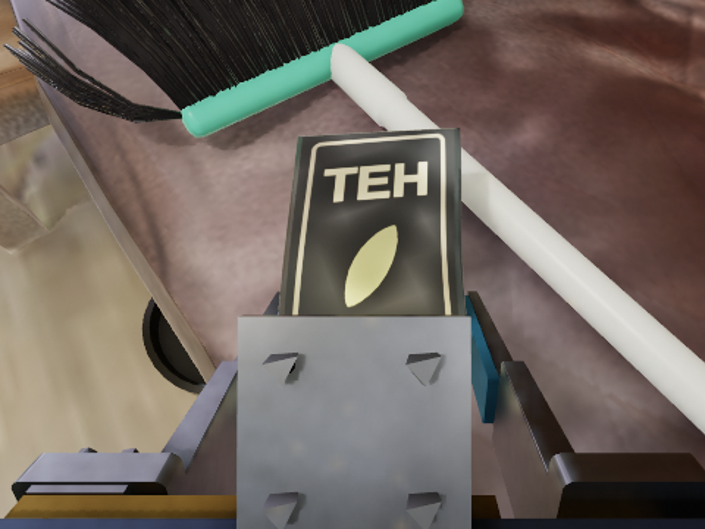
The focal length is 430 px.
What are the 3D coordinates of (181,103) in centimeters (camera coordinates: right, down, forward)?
(-9.2, -8.8, 24.4)

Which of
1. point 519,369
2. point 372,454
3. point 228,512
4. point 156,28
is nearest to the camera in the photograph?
point 372,454

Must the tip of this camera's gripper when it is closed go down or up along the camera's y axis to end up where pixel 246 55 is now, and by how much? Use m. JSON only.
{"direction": "up", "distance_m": 0.136}

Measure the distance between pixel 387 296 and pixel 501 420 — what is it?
0.159 feet

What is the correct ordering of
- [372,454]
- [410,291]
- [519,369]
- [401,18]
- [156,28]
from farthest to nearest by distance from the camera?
[401,18] → [156,28] → [410,291] → [519,369] → [372,454]

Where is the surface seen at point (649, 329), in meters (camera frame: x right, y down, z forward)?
(0.120, 0.027, 0.165)

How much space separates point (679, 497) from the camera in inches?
2.70

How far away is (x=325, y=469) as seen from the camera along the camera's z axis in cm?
5.0

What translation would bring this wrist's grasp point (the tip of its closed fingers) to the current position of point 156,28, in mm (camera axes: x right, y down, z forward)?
(-109, -138, 69)

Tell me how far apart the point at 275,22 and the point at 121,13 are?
77 mm

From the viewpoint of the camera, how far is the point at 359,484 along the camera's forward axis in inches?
1.96

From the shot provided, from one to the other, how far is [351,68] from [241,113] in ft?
0.229

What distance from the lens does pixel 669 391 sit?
0.529 ft

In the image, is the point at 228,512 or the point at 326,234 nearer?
the point at 228,512

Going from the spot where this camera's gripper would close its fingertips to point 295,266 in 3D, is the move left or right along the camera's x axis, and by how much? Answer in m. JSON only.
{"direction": "left", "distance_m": 0.028}

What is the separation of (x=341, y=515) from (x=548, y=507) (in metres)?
0.048

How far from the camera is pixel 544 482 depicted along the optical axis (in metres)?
0.078

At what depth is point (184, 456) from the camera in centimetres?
8.6

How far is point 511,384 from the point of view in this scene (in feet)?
0.328

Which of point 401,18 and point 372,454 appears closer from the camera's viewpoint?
point 372,454

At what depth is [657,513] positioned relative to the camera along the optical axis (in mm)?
70

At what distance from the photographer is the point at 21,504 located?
7.4cm

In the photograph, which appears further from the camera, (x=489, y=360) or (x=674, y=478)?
(x=489, y=360)

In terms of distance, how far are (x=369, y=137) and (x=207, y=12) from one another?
0.444 feet

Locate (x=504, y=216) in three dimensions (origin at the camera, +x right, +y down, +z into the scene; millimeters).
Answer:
(73, -23, 200)

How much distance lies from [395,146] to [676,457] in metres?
0.130

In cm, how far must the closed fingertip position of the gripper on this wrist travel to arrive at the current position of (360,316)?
11.2
